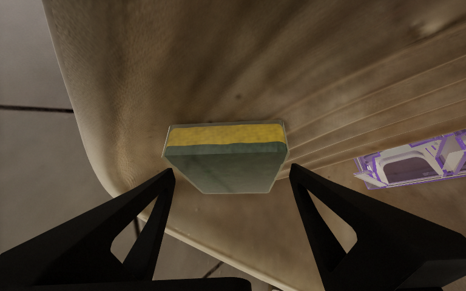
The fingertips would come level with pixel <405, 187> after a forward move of 12cm.
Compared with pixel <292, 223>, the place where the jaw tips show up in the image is higher.
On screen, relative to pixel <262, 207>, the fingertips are higher.
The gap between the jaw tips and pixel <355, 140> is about 11cm.
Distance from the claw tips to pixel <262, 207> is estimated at 18cm.
